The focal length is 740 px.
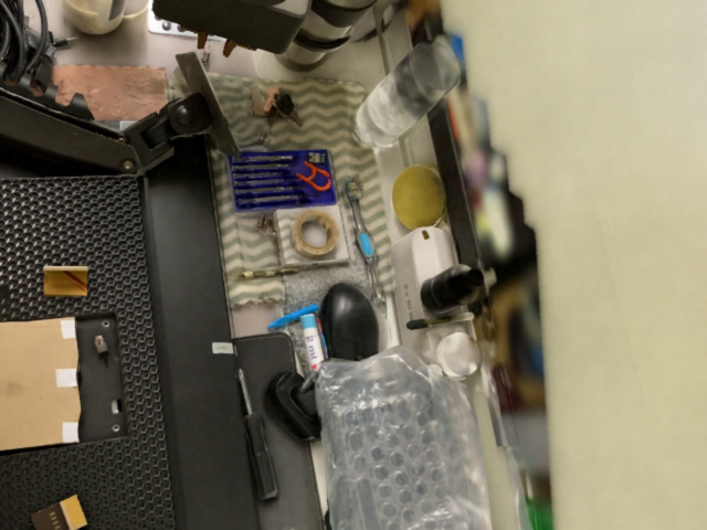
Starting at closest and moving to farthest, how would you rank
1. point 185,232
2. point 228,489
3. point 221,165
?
1. point 228,489
2. point 185,232
3. point 221,165

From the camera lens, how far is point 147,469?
0.67 metres

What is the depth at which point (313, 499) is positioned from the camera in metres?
0.77

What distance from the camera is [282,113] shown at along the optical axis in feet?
2.87

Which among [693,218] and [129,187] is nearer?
[693,218]

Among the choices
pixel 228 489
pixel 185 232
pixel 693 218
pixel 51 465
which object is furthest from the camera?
pixel 185 232

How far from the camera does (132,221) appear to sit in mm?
730

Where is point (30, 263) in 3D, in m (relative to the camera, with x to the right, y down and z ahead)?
(-0.299, -0.002, 0.687)

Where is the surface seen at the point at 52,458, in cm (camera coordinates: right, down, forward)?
(-26.3, 17.0, 64.9)

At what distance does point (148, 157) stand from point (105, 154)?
0.04m

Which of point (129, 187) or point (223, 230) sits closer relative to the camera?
point (129, 187)

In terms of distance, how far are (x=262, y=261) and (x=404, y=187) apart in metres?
0.18

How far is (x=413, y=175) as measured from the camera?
0.85 meters

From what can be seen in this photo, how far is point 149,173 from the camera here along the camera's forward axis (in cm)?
78.7

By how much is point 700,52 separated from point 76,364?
0.57 m

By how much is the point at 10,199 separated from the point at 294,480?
1.289ft

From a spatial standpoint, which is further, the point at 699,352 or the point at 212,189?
the point at 212,189

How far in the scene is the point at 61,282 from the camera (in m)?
0.69

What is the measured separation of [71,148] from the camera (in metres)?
0.73

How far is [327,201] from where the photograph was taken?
865mm

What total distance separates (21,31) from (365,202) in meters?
0.41

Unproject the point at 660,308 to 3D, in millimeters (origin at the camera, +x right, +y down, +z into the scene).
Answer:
(237, 34, 573)

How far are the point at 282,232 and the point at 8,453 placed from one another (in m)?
0.35
